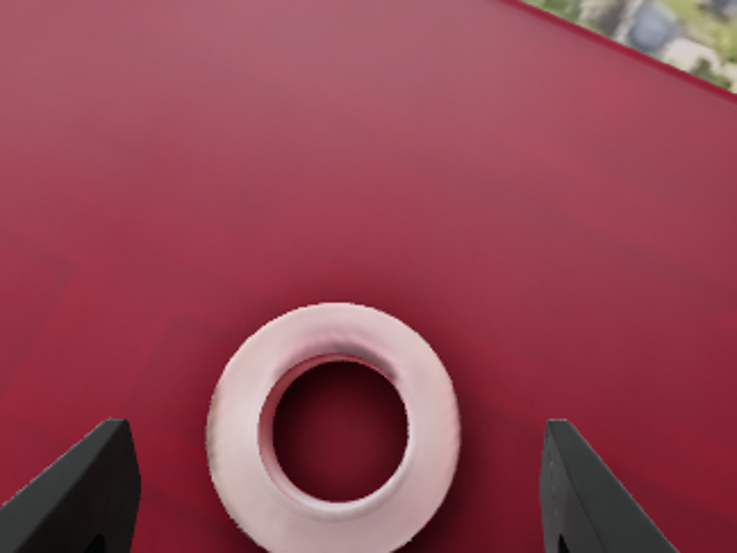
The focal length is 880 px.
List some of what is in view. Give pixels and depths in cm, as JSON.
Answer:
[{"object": "tape roll", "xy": [399, 508], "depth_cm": 15.6}]

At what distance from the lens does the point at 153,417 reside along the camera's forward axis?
0.178 meters

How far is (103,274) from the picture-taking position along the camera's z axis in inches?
7.21

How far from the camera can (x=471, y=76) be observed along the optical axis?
187mm

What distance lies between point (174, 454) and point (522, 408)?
6.8cm

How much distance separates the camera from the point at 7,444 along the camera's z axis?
179 millimetres

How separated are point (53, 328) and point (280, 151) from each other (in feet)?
0.189

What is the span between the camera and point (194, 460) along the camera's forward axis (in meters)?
0.177

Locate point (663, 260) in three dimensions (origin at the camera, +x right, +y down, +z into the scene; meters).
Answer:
(0.060, -0.004, 0.179)

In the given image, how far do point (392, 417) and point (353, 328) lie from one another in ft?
0.082

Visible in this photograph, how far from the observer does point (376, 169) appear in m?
0.184

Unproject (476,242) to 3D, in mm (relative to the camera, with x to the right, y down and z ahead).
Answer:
(22, -8, 181)

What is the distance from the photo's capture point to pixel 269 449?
17.0cm

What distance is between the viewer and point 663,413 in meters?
0.175
